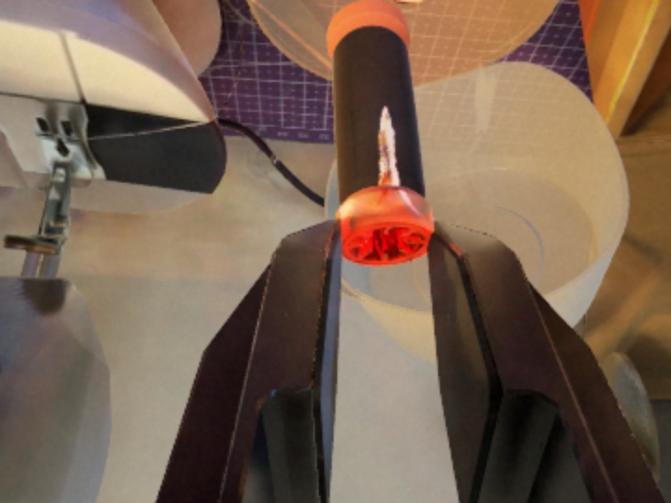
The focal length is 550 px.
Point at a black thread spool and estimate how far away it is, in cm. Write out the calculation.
Pixel: (366, 97)
Opposite edges: (357, 2), (390, 264)
Size in pixels = sqrt((390 - 357)^2 + (264 - 2)^2) = 264 px
Actual size: about 5.7 cm
Distance = focal length * actual size / size in pixels = 550 * 5.7 / 264 = 11.9 cm
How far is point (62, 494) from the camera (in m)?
0.138
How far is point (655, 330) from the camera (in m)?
0.207
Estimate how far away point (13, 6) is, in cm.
13.2
